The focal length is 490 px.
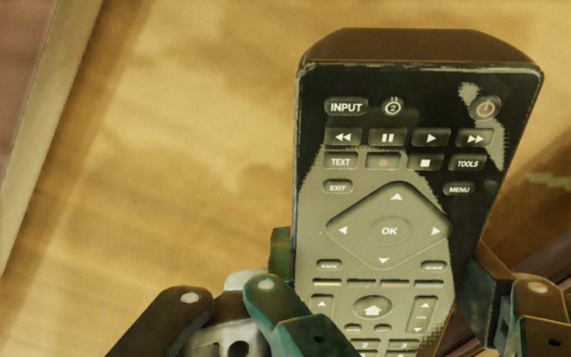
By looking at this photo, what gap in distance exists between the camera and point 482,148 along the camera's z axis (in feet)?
0.39

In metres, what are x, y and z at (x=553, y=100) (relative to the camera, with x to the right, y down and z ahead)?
(0.148, -0.043, 0.272)

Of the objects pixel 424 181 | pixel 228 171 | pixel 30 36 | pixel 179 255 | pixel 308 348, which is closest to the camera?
pixel 308 348

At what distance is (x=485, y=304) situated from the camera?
13.7 centimetres

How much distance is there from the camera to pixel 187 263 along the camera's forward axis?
367 millimetres

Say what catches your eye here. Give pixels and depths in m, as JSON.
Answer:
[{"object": "black remote control", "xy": [425, 100], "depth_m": 0.111}]

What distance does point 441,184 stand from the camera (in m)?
0.13

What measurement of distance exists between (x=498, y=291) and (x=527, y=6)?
0.17 m

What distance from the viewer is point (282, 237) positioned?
157 millimetres

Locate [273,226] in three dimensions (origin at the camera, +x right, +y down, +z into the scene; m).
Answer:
(-0.008, 0.033, 0.340)

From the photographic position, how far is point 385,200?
0.428ft

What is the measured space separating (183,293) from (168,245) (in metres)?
0.24

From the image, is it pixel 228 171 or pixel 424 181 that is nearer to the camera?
pixel 424 181

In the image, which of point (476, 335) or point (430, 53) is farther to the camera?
point (476, 335)

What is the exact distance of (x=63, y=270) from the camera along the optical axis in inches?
14.81

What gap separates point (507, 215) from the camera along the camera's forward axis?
0.33 m

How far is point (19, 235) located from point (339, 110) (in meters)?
0.32

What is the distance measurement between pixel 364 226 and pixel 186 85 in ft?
0.55
